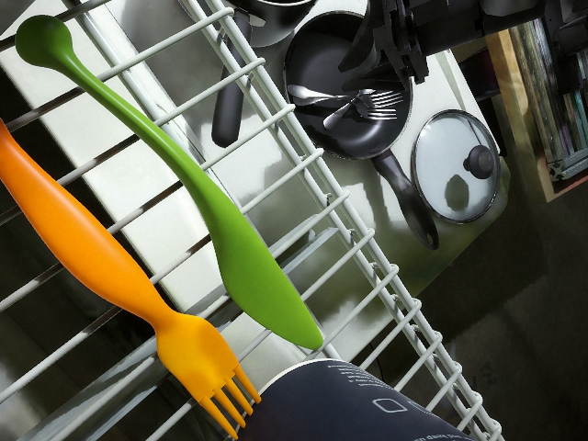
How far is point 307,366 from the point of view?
17.0cm

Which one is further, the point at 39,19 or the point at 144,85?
the point at 144,85

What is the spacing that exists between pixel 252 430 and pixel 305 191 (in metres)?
0.391

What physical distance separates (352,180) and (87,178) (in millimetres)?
352

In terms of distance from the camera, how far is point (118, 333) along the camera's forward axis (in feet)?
3.630

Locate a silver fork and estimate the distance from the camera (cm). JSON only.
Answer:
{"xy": [366, 99], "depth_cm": 55.1}

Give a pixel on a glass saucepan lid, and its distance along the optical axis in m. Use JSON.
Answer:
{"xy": [458, 152], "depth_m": 0.596}

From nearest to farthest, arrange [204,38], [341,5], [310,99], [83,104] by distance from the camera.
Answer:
[83,104], [204,38], [310,99], [341,5]

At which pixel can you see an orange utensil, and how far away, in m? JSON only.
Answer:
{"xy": [51, 208], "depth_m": 0.129}

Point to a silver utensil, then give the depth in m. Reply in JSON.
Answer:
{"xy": [299, 93], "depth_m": 0.495}

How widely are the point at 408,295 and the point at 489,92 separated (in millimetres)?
815

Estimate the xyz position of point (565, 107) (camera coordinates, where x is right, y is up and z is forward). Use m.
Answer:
(0.581, 0.241, 0.804)

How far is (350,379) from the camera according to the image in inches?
6.02

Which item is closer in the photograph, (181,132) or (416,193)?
(181,132)

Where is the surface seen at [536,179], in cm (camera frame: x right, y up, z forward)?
(51.1, 8.6, 79.4)

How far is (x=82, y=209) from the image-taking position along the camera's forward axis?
134 millimetres

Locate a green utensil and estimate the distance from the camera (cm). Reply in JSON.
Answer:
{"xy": [256, 263], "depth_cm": 16.1}

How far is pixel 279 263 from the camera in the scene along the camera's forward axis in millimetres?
198

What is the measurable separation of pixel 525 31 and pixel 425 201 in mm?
446

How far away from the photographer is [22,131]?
1159 mm

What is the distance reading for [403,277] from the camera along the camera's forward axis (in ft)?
1.905

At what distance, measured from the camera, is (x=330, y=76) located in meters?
0.538
